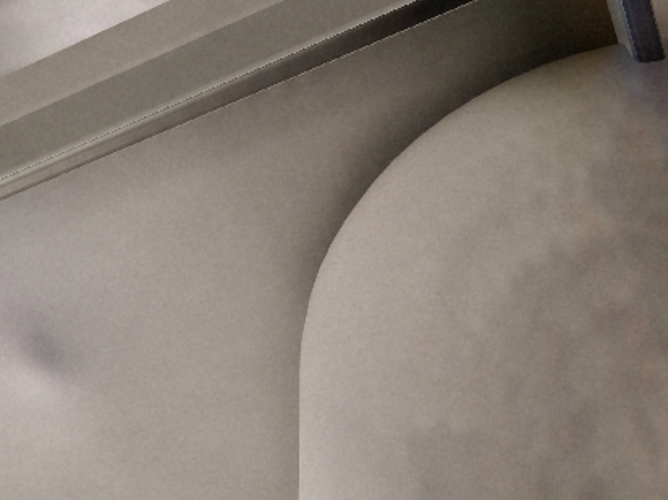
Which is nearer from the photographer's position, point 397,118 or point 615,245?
point 615,245

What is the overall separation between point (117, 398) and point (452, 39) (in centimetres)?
9.0

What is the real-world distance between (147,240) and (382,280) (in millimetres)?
51

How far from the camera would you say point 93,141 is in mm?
153

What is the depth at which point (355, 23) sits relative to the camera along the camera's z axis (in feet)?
0.476

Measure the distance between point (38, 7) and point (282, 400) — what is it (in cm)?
53.7

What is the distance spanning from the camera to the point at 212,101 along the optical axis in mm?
150

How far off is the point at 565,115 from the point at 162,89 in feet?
0.174

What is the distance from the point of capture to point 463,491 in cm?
10.8

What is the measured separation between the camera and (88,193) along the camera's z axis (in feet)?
0.575

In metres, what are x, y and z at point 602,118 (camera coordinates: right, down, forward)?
(0.033, -0.016, 0.142)

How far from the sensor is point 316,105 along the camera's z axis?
0.168 metres

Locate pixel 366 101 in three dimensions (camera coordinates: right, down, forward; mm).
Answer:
(5, -22, 168)

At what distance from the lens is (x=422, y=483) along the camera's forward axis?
0.114 metres

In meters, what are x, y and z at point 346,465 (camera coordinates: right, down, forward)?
(0.002, 0.025, 0.130)

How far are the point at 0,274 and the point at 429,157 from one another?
0.248ft

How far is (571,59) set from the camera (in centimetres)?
15.8

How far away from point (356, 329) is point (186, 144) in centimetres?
4.4

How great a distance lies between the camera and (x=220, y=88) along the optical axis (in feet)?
0.489
